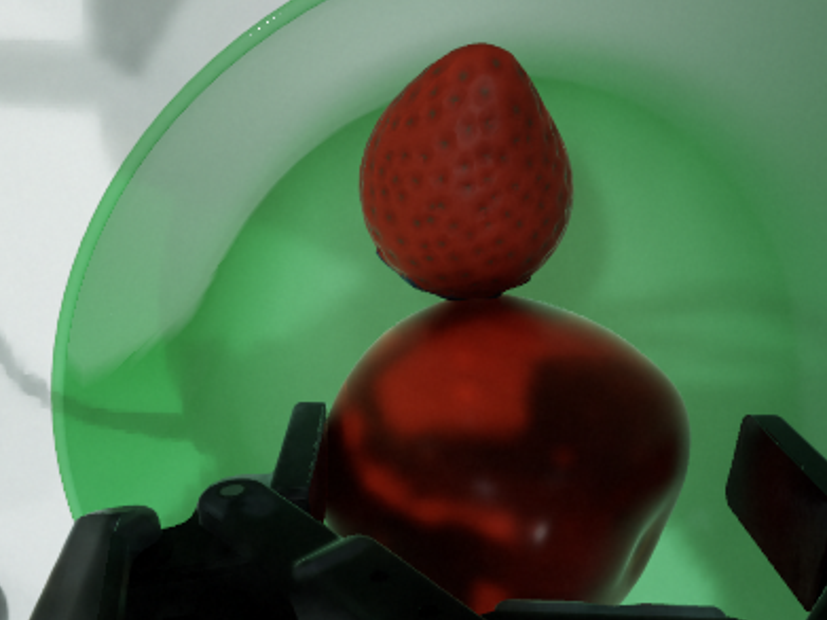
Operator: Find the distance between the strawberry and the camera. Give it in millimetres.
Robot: 137 millimeters
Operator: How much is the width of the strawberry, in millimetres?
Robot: 40 millimeters
